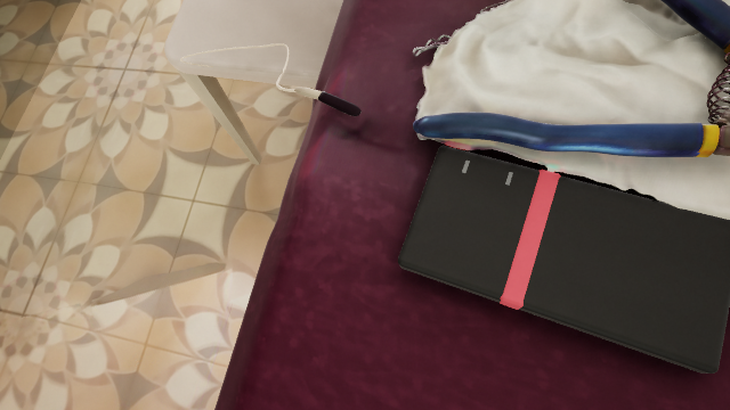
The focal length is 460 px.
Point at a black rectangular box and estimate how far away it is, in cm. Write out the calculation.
Pixel: (611, 251)
Edge pixels: (555, 322), (602, 186)
Size in pixels = √((602 - 555)² + (322 - 186)²) = 144 px
Actual size ≈ 6.8 cm
Distance = focal length · actual size / size in pixels = 460 · 6.8 / 144 = 21.7 cm
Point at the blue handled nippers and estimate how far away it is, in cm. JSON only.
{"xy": [500, 130], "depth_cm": 22.3}
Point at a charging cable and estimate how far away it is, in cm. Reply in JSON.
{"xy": [322, 97], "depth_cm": 27.4}
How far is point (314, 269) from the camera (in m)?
0.245
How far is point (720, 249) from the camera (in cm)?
19.9
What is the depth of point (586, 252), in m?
0.209
